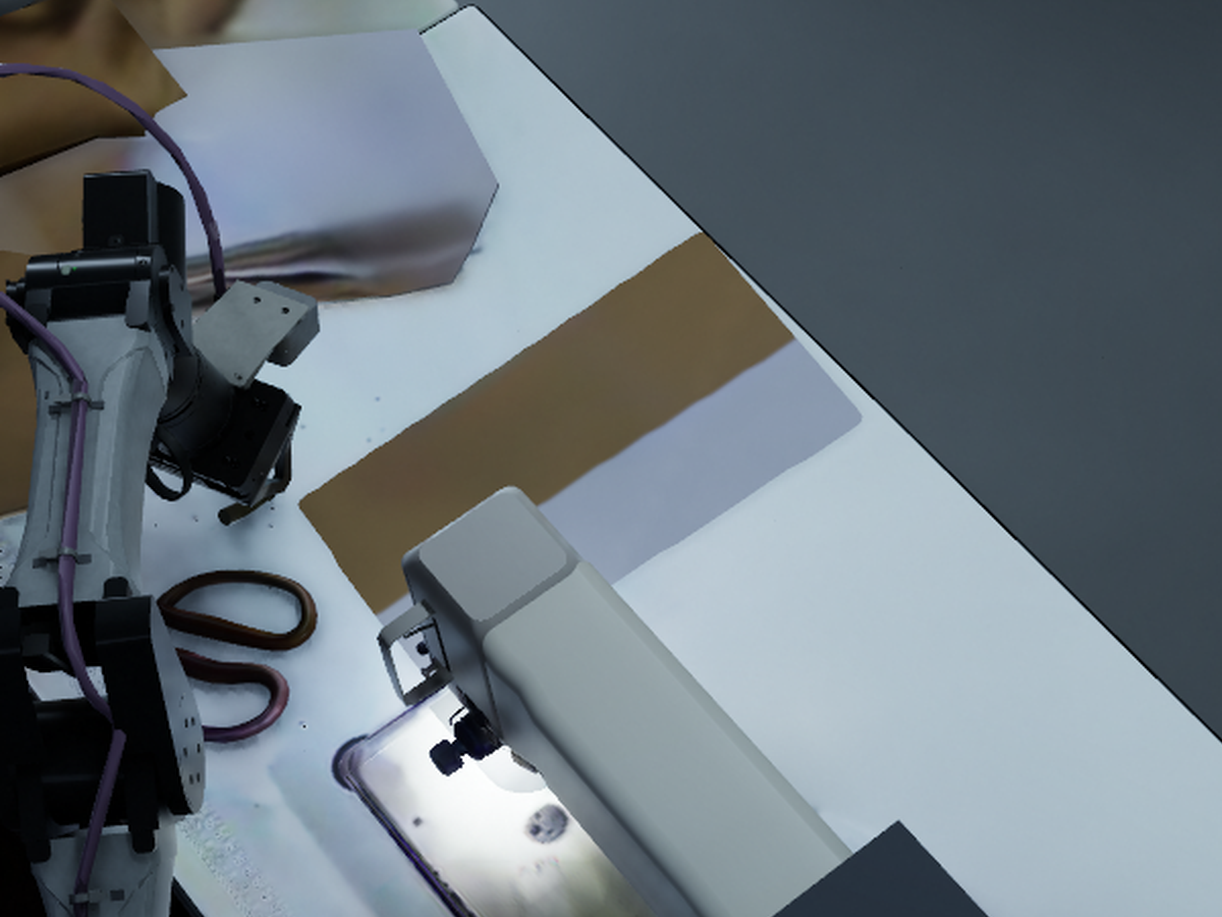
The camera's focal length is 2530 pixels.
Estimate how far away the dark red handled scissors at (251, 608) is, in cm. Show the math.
Real size ≈ 10.0 cm
Edge pixels: (165, 591), (317, 622)
Size in pixels = √((317 - 165)² + (622 - 591)²) = 155 px
Distance from the camera = focal length · real size / size in pixels = 2530 · 10.0 / 155 = 163.2 cm
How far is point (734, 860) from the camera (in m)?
1.235
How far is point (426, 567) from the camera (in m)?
1.319
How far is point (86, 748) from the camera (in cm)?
121.4
